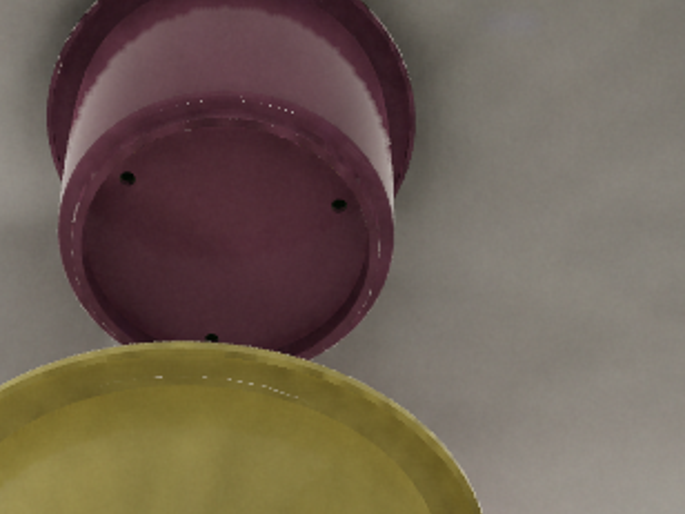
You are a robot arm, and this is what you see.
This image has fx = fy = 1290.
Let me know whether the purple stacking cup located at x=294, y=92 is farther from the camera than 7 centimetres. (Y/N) Y
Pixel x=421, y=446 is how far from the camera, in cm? ~12.9 centimetres
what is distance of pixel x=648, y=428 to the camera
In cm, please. ~26.4 centimetres
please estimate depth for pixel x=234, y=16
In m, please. ~0.185 metres
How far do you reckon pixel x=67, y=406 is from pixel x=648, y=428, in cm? ~16.8 centimetres
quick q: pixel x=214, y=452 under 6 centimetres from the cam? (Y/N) N
